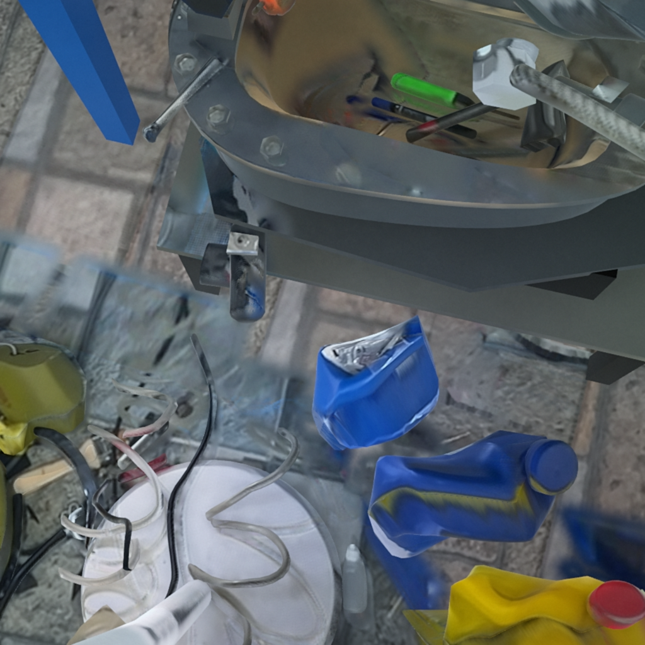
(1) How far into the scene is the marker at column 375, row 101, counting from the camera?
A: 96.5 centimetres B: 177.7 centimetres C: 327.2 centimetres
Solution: A
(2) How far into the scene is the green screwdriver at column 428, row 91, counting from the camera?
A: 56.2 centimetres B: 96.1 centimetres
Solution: B
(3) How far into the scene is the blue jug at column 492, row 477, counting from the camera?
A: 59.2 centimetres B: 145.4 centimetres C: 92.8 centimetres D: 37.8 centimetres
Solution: C
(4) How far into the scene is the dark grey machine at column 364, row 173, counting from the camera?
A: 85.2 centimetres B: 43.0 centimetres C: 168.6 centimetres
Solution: A
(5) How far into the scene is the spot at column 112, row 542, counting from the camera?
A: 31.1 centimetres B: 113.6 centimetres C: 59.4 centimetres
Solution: B
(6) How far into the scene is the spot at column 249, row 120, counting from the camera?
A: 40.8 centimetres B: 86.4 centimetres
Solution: B
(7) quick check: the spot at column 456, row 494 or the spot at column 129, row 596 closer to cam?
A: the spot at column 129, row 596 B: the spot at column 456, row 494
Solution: B
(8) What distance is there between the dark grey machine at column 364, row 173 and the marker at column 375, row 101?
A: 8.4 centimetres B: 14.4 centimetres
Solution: B
